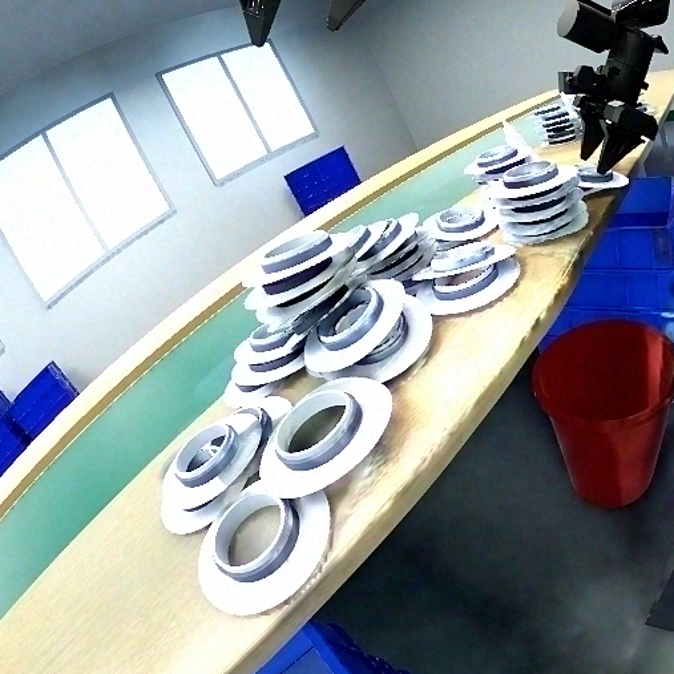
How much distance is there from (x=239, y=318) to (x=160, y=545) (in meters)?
0.55

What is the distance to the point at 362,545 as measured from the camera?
0.21m

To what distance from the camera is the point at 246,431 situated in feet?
1.07

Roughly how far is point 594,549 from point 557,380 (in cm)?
37.1

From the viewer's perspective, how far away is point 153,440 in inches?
20.48

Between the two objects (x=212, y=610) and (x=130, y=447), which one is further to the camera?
(x=130, y=447)

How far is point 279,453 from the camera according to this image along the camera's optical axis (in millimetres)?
255

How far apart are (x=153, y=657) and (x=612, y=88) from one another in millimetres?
718

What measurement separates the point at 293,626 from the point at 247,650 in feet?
0.10

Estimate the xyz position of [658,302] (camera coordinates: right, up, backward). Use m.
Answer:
(0.655, 0.076, -0.610)

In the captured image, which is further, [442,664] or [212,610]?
[442,664]

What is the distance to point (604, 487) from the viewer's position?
595 mm

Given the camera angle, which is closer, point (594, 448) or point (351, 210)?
point (594, 448)

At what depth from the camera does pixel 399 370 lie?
0.30 m

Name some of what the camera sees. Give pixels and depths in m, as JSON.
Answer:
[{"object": "ring", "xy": [481, 222], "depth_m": 0.478}, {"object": "blue crate", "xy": [605, 286], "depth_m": 0.693}, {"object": "red tub", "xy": [600, 378], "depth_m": 0.705}]

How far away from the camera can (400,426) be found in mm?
263

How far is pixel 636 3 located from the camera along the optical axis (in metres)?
0.24

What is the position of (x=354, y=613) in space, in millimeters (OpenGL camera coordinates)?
(20, -640, -755)
